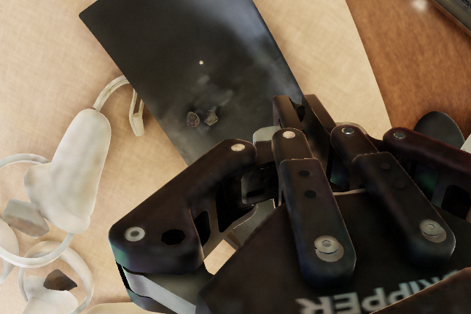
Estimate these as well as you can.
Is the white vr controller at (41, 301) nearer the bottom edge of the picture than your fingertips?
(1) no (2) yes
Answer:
2
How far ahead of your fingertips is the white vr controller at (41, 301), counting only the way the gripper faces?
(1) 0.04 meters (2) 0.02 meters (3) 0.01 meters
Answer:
1
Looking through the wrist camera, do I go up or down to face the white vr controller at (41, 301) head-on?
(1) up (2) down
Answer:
2
